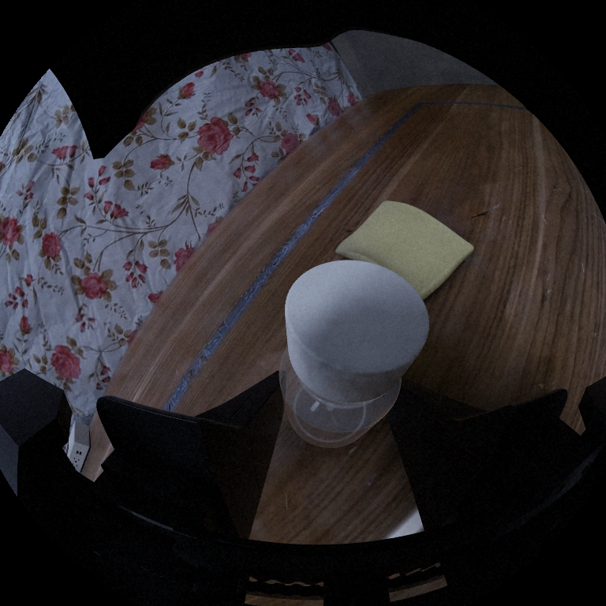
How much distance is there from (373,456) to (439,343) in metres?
0.086

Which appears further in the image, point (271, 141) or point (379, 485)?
point (271, 141)

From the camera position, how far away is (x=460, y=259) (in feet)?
0.494

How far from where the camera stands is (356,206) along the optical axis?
10.27 inches

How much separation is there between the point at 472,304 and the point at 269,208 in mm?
332

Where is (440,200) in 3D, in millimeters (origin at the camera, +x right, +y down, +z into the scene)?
(142, -106, 201)

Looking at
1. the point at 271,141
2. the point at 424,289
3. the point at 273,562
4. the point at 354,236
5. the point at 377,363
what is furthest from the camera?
the point at 271,141

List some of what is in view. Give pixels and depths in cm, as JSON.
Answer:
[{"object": "clear bottle", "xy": [341, 431], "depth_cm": 6.8}, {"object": "white bottle cap", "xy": [365, 321], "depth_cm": 5.4}]

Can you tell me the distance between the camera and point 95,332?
0.370m

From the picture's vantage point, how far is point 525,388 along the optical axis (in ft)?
0.306

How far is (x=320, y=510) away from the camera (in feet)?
0.383

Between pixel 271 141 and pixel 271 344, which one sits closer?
pixel 271 344

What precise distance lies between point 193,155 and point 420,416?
0.534m

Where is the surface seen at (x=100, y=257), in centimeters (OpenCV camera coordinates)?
(-39.8, -8.9, 34.3)

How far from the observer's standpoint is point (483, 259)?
0.149m

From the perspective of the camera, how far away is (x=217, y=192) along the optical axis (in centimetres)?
44.4

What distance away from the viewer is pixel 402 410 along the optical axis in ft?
0.260

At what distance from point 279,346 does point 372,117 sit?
1.748ft
